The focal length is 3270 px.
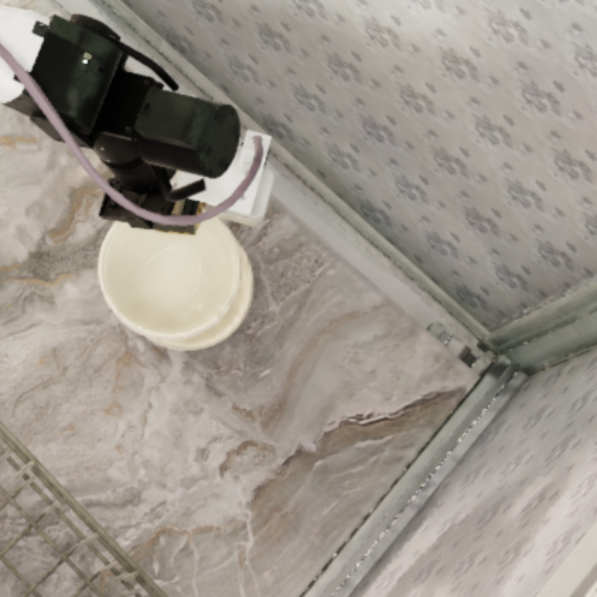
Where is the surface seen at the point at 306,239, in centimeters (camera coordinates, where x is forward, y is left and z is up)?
(286.7, -0.7, 5.1)

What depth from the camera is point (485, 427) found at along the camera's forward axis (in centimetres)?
289.7

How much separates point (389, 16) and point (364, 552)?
22.20 inches

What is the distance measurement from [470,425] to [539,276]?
0.650 ft

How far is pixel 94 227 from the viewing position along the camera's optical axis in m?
2.829

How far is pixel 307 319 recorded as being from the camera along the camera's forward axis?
9.373 feet

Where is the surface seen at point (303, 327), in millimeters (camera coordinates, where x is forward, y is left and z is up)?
(2855, -4, -25)

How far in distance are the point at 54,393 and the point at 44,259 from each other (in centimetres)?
11.7

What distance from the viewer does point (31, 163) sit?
9.271 feet

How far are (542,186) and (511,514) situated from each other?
266mm

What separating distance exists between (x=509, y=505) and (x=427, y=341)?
1.253 feet

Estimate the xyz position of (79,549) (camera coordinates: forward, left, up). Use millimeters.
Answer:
(2787, 186, -214)

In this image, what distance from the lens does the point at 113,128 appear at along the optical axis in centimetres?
243.7

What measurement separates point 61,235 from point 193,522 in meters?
0.272

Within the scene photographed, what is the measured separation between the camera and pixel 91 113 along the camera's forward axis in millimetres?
2410

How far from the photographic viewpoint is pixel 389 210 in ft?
9.455

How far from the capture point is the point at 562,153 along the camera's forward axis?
2.480m

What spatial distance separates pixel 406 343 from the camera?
2872 mm
